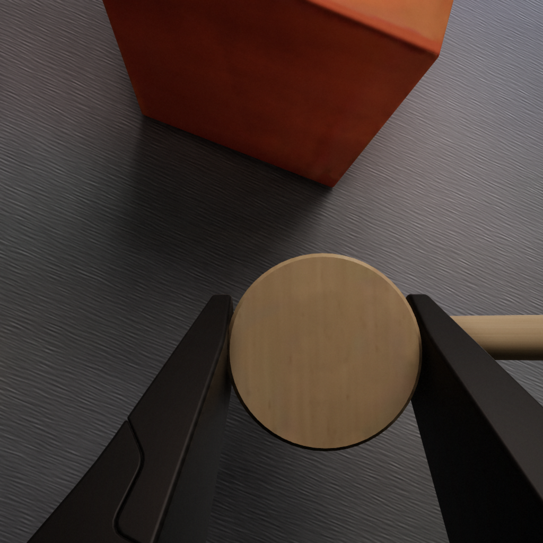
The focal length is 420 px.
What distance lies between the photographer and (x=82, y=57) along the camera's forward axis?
0.630 feet

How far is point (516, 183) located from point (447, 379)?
18.0 centimetres

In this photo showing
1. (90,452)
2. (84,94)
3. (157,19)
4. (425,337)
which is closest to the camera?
(425,337)

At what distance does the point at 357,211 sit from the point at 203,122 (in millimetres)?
81

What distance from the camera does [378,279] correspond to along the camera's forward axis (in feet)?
0.27

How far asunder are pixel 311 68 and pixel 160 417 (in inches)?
4.14

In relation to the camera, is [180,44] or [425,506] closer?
[180,44]

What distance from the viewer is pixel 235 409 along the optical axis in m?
0.18

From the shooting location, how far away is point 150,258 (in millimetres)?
183

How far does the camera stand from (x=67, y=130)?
186 mm

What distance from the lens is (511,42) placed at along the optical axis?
0.22 meters

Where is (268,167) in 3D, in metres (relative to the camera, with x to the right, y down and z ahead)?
(-0.001, -0.049, 0.196)

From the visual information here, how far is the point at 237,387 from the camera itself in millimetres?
80

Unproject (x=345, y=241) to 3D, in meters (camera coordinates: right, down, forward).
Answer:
(0.035, -0.014, 0.196)

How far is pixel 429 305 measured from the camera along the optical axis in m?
0.09

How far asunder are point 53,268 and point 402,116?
0.588 feet

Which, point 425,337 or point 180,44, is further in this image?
point 180,44

